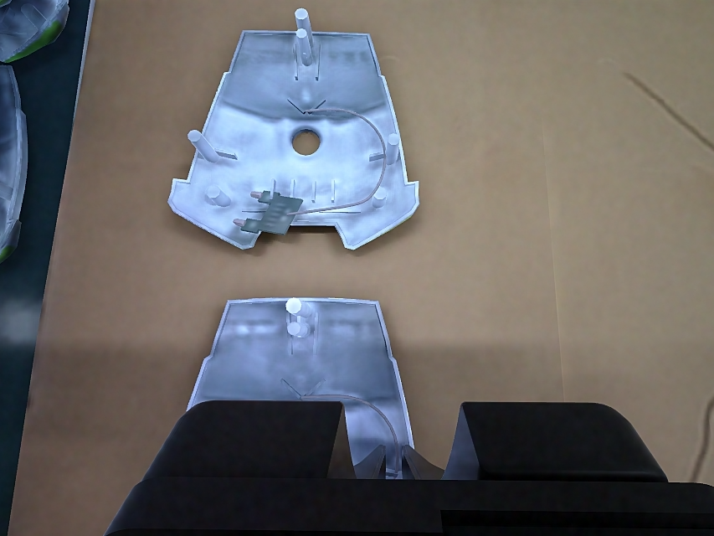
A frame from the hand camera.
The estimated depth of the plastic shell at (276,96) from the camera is 0.203 metres.
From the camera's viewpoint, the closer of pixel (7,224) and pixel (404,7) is pixel (7,224).
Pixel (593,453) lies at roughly 0.042 metres from the camera.
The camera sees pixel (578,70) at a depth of 0.209 metres.
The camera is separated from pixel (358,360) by 0.167 metres.
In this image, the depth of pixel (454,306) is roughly 0.188 metres.
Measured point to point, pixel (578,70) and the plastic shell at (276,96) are 0.160 metres apart.
